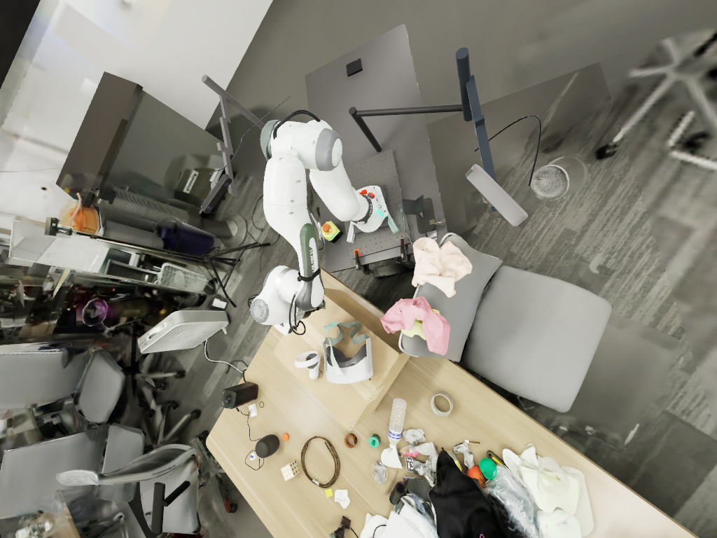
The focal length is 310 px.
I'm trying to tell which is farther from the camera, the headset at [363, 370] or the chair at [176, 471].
chair
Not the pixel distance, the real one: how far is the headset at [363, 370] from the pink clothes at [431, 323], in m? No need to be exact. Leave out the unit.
0.30
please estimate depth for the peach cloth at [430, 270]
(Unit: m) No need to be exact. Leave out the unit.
0.96
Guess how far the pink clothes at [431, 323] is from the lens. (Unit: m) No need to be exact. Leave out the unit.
0.97
